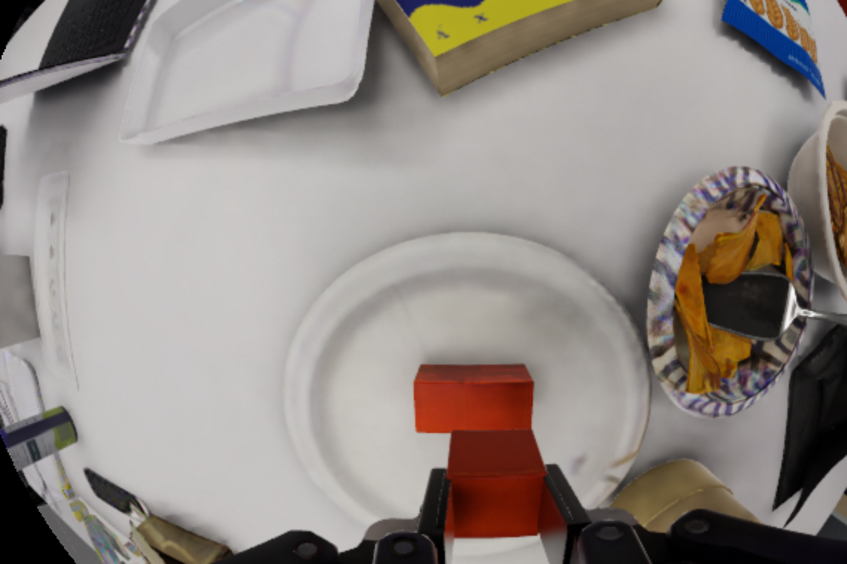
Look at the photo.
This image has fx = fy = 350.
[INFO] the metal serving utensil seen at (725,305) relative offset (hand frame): Right: 150 mm, up: 52 mm, forward: 73 mm
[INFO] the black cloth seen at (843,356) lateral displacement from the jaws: Right: 309 mm
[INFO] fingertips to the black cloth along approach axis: 70 mm
